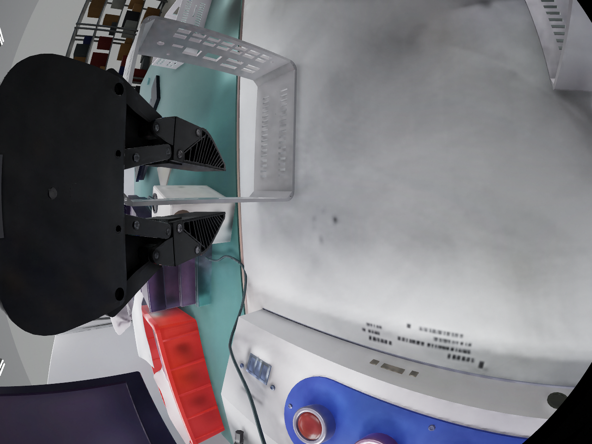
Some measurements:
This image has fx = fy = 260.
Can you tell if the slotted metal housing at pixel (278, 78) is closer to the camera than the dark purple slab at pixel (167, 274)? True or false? true
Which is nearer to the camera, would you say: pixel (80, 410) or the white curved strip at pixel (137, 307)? pixel (80, 410)
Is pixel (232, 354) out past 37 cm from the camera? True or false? false
